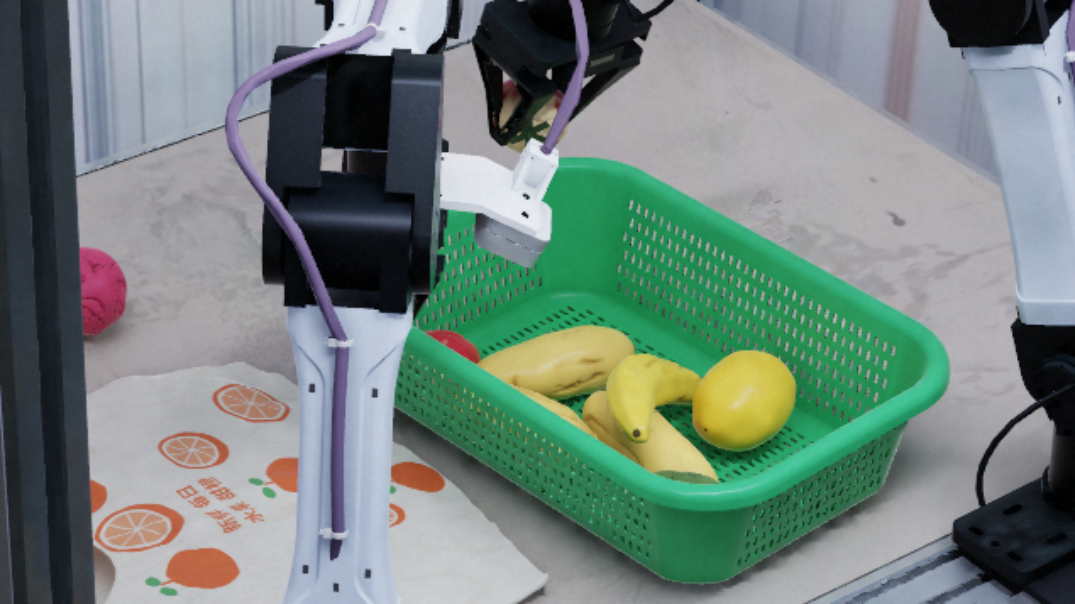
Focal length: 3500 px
camera range to the yellow fake lemon = 2.3 m
